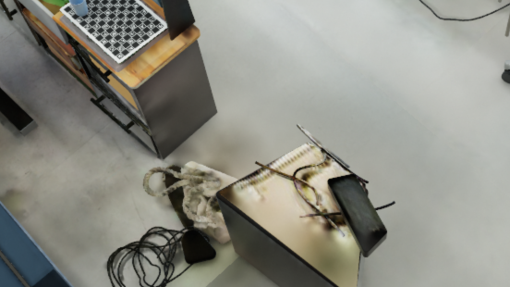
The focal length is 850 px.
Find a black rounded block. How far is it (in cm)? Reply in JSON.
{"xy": [194, 251], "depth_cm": 288.8}
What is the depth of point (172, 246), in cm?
292.9
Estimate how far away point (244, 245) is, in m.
2.740
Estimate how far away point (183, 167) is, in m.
3.048
